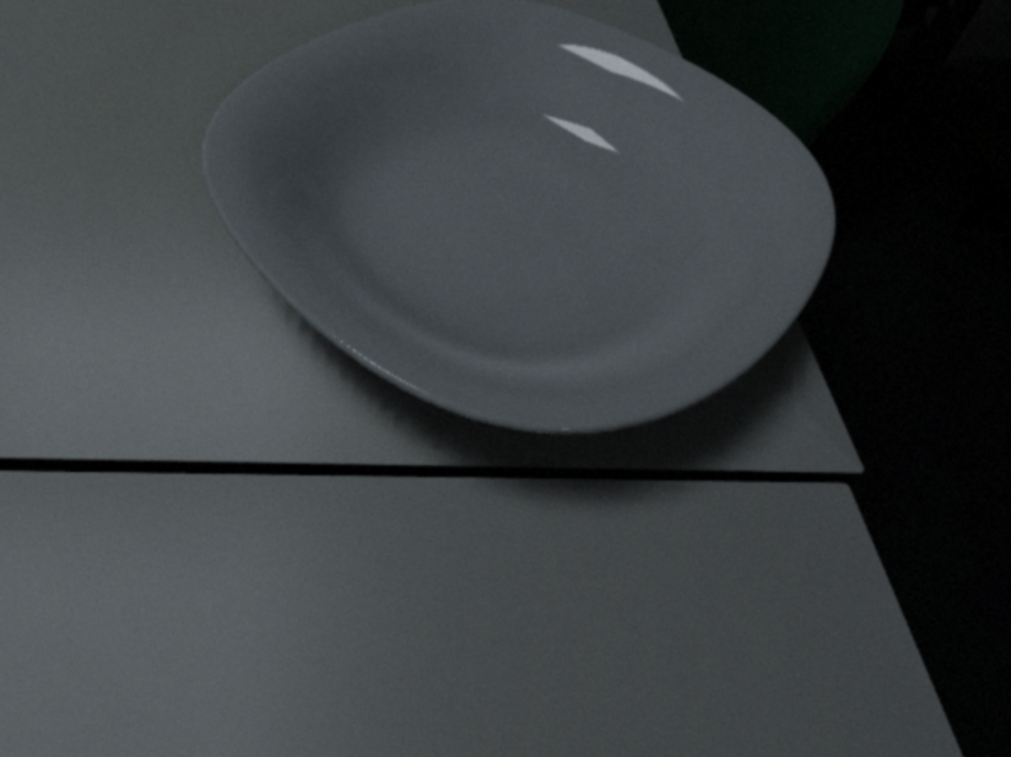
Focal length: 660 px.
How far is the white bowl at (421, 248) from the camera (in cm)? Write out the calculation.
Actual span ~ 21.1 cm
Opposite edges: (249, 77), (778, 341)
Span in the image = sqrt((778 - 249)**2 + (341 - 77)**2) = 591 px
Distance = focal length * actual span / span in the image = 660 * 21.1 / 591 = 23.6 cm
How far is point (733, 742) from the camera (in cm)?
16.7
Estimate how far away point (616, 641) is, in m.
0.180
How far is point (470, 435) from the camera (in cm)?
21.6
